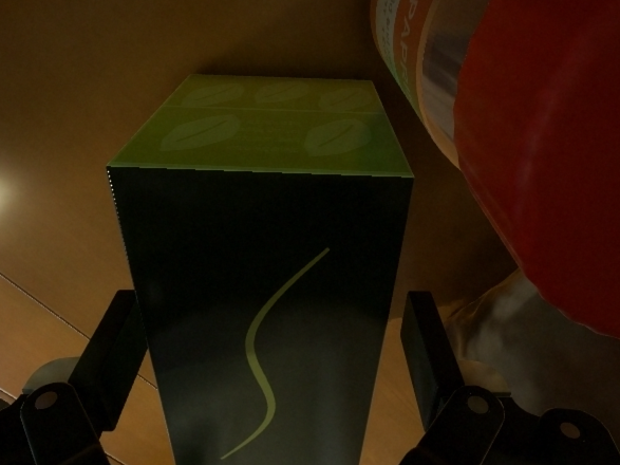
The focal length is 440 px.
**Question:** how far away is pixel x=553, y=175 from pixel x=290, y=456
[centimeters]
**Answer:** Close to 14.4 cm.

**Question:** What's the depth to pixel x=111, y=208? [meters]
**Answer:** The depth is 0.193 m.

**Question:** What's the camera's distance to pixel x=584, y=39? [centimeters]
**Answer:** It's 3.5 cm away.

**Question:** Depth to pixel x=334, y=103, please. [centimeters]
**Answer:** Maybe 13.6 cm.

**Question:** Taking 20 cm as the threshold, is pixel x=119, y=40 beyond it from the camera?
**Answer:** no

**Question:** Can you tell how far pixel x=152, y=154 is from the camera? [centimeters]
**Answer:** The camera is 9.9 cm from pixel x=152, y=154.

